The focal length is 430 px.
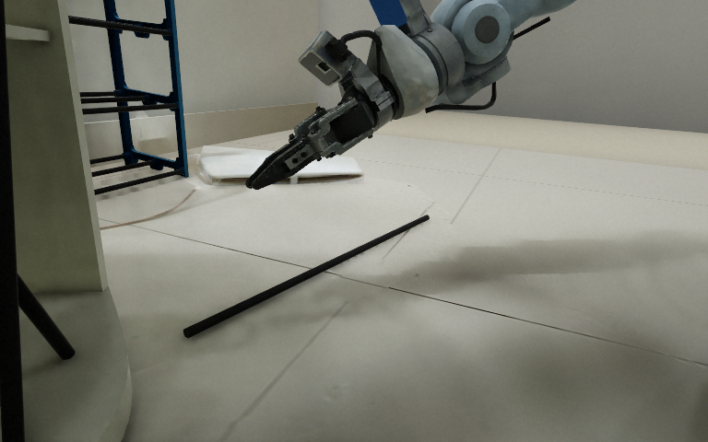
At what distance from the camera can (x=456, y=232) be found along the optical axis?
0.765 m

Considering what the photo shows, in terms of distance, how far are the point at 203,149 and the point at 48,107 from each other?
915mm

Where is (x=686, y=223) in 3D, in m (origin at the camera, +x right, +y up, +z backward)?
(0.688, -0.005, -0.893)

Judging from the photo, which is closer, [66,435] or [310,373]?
[66,435]

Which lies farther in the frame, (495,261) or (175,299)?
(495,261)

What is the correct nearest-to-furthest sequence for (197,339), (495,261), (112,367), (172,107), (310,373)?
1. (112,367)
2. (310,373)
3. (197,339)
4. (495,261)
5. (172,107)

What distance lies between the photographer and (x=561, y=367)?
41.7 cm

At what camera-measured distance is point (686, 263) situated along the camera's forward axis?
684mm

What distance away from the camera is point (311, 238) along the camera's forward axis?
69.8 cm

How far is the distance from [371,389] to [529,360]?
0.546ft

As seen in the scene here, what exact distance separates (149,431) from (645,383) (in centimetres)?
43.1

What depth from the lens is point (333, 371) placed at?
39.4 cm

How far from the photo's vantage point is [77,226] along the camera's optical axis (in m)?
0.413

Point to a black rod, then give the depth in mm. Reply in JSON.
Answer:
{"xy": [251, 301], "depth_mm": 487}

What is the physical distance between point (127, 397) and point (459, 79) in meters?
0.427

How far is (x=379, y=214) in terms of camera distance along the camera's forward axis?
0.841 metres

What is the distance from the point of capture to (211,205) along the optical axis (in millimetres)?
833

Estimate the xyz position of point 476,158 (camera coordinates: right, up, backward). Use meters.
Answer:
(0.418, 0.213, -1.474)
